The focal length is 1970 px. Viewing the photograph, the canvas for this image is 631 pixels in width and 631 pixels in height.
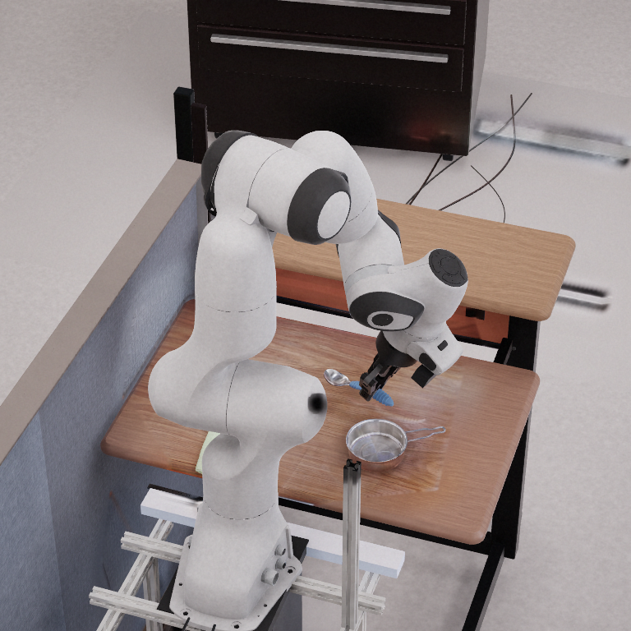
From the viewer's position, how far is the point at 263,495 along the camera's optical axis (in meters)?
2.858

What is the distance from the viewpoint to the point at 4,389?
4231 mm

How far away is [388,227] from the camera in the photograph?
3003 millimetres

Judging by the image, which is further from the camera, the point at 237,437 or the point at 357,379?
the point at 357,379

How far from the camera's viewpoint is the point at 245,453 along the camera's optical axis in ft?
9.143

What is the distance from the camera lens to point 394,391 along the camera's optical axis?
10.826 ft

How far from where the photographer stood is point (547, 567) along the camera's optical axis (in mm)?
3844

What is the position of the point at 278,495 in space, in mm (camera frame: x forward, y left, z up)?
(3134, 58, -286)

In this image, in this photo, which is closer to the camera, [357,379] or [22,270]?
[357,379]

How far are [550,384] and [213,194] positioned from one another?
5.760 ft

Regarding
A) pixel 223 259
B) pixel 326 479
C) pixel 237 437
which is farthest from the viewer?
pixel 326 479

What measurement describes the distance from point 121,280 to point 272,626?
0.629 meters

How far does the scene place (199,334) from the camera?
2.687 metres

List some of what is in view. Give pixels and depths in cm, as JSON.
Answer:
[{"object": "silver metal pan", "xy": [384, 437], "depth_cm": 321.5}]

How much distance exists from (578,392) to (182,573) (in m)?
1.488

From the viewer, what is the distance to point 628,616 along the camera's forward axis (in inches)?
147.60

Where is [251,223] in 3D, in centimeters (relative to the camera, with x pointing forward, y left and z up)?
(260.4, 8.5, 12.2)

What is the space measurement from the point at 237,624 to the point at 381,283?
54.5 cm
